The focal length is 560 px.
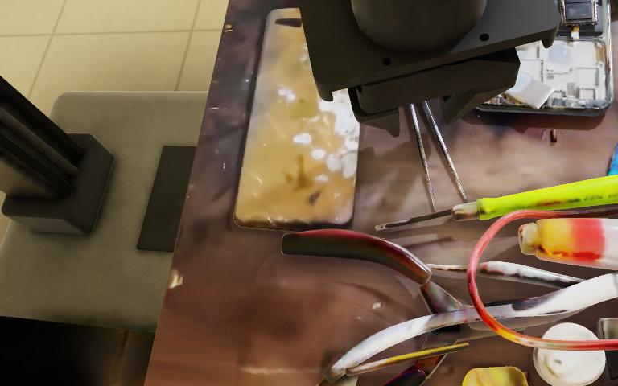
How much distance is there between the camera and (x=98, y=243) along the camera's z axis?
3.158 ft

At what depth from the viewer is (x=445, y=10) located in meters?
0.209

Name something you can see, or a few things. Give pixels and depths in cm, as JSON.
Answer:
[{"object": "neon yellow-green screwdriver", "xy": [602, 187], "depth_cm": 29.1}, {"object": "metal tweezers", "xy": [438, 134], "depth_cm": 33.5}, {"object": "dark red tool handle", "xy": [409, 268], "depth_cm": 29.2}]

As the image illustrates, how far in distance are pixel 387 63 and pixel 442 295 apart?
126 millimetres

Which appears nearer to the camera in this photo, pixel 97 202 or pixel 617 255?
pixel 617 255

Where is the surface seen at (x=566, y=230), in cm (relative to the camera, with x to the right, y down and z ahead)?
(12.9, 1.9, 28.0)

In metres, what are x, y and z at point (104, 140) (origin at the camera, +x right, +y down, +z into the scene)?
(-0.386, -0.099, 1.054)

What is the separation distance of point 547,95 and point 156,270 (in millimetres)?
735

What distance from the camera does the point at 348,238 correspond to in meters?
0.305

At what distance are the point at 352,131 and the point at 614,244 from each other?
0.515 ft

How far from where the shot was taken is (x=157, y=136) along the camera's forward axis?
3.392 feet

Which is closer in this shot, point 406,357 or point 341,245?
point 406,357

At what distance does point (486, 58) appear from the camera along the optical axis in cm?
23.9

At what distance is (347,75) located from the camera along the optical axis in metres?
0.231

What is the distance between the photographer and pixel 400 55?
0.230 metres

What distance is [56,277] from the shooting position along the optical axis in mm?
951

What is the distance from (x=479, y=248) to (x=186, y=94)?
879mm

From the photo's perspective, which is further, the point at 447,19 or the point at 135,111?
the point at 135,111
